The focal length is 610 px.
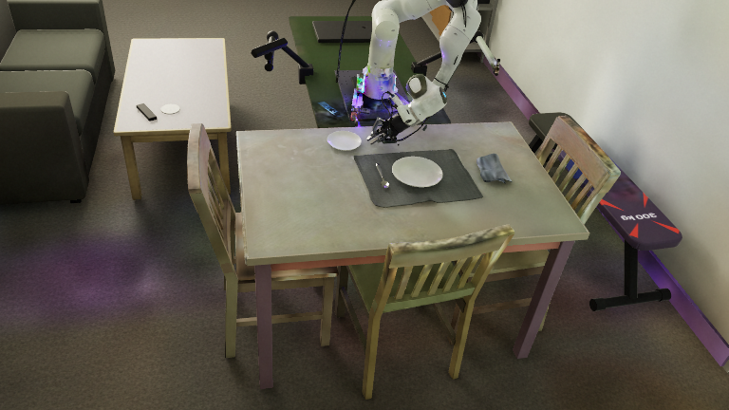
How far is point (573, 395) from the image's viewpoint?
255.3cm

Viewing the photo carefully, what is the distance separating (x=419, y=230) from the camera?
212.6 cm

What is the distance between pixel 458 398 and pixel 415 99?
122.1 centimetres

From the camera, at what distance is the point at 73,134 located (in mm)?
2988

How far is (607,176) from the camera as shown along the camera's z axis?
2268 millimetres

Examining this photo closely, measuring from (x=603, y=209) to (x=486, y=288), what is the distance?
0.666 m

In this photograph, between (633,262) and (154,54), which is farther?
(154,54)

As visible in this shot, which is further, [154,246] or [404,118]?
[154,246]

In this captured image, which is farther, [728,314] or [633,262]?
[633,262]

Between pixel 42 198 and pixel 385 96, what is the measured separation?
182.9cm

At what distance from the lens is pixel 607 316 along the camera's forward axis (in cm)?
291.3

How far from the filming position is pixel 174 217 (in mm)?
3195

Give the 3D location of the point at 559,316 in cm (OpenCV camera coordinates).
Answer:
(92.1, 52.7, 288.8)

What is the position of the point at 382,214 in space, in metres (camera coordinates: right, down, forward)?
(0.062, 0.035, 2.173)

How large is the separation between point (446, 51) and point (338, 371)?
1.374 metres

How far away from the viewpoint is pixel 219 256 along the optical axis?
2190 mm

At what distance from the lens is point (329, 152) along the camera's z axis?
244.8 centimetres
